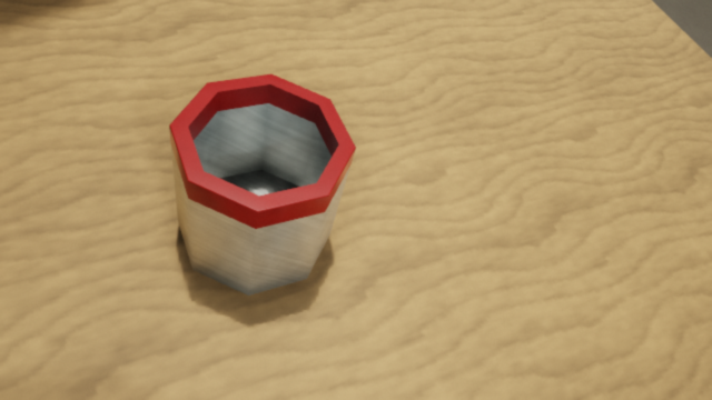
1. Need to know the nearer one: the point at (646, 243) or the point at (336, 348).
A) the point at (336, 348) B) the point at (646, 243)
A) the point at (336, 348)
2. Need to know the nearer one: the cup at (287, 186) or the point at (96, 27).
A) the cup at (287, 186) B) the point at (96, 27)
A) the cup at (287, 186)
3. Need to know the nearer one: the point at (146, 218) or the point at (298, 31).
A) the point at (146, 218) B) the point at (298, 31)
A) the point at (146, 218)
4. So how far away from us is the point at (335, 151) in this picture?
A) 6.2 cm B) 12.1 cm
B) 12.1 cm
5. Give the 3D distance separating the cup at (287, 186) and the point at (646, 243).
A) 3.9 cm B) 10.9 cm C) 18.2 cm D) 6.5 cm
B) 10.9 cm
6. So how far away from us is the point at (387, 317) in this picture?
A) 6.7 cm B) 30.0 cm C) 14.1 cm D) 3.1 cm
C) 14.1 cm
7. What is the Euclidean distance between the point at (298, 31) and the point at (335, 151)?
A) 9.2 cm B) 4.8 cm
A) 9.2 cm
